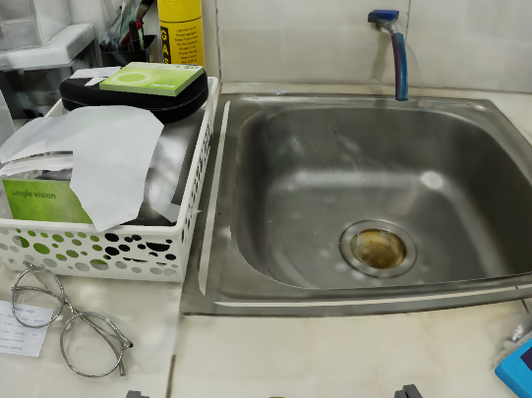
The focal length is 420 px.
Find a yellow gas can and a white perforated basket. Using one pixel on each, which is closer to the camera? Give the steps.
Yellow gas can: pixel (185, 6), depth ≈ 55.4 cm
White perforated basket: pixel (5, 248), depth ≈ 35.3 cm
Comparison: 35.3 < 55.4
Closer: white perforated basket
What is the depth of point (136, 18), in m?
0.596
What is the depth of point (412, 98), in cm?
63.6
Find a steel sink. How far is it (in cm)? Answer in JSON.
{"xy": [371, 235], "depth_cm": 61.0}
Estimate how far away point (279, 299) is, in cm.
33.9
